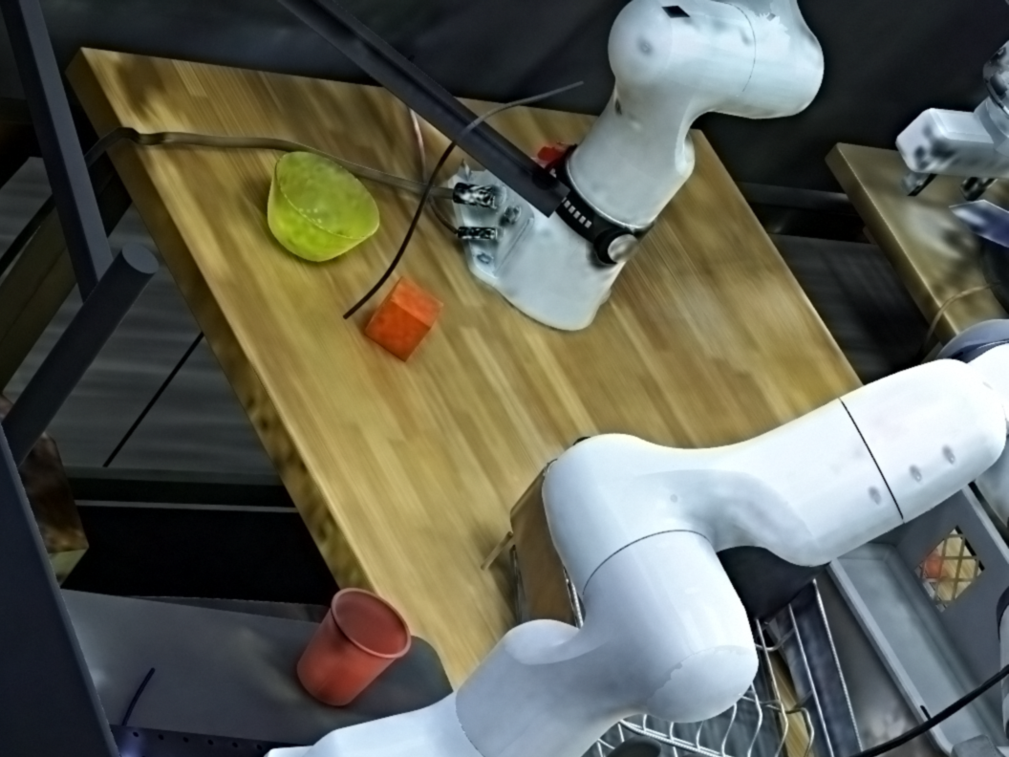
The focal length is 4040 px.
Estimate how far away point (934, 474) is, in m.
3.088
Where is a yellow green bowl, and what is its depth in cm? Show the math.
Pixel: (300, 216)
Opposite edges: (275, 167), (354, 246)
Apparent size = √((354 − 275)² + (246 − 167)²) = 112 px
Actual size ≈ 11.4 cm
Distance = focal length × actual size ÷ apparent size = 4040 × 11.4 ÷ 112 = 411.2 cm
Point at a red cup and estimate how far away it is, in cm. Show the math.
Pixel: (350, 642)
Opposite edges: (305, 688), (390, 604)
Apparent size = √((390 − 305)² + (688 − 604)²) = 120 px
Actual size ≈ 10.4 cm
Distance = focal length × actual size ÷ apparent size = 4040 × 10.4 ÷ 120 = 350.1 cm
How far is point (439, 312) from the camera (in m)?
4.031
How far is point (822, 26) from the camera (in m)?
4.843
